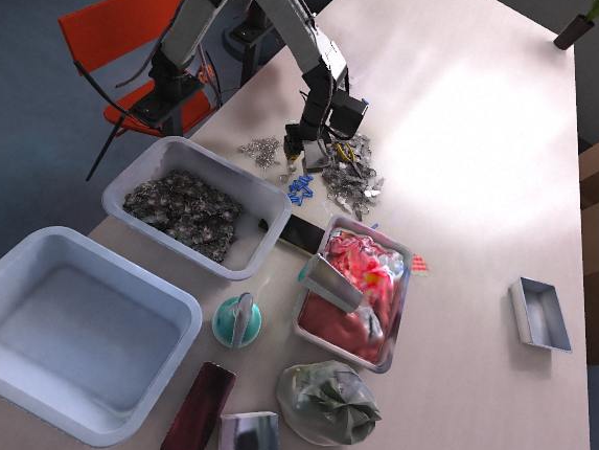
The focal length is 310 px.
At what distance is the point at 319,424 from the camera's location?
49.3 cm

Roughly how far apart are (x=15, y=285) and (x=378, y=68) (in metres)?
1.24

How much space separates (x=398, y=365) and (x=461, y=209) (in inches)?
20.67

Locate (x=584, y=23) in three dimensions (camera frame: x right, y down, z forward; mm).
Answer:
(1441, -1017, 1601)

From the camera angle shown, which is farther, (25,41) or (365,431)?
(25,41)

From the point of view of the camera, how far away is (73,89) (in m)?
1.64

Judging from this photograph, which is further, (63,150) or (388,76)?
(63,150)

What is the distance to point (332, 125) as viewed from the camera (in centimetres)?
66.1

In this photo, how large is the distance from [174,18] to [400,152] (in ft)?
2.34

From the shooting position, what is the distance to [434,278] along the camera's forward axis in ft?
2.65

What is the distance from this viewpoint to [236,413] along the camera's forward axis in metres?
0.55

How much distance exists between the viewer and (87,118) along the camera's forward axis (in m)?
1.58

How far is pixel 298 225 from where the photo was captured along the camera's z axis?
2.472 ft

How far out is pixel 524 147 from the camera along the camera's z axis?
3.924 feet

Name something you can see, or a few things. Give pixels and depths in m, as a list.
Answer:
- grey green plastic bag (303,391): 0.504 m
- light blue tub (104,380): 0.521 m

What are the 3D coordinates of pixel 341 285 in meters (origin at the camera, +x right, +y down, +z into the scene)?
(0.080, 0.115, 0.590)

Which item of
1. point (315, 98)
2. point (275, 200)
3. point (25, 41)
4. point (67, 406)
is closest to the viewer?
point (67, 406)

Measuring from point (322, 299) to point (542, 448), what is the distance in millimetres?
593
